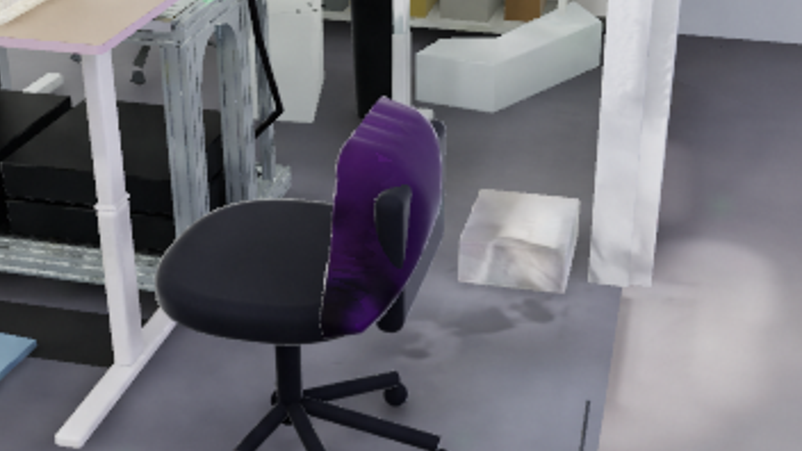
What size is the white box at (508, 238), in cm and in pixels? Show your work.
Real span ≈ 27.8 cm
Endpoints: (462, 233), (573, 246)
Span in pixels = sqrt((573 - 462)^2 + (246 - 233)^2) = 112 px
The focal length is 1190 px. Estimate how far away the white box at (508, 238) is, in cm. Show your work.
Depth = focal length * real span / span in pixels = 1190 * 27.8 / 112 = 295.4 cm
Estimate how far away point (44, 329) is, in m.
2.762
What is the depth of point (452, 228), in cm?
325.3
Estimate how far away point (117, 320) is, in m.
2.517
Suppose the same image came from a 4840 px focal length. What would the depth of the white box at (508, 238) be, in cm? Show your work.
Depth = focal length * real span / span in pixels = 4840 * 27.8 / 112 = 1201.4 cm
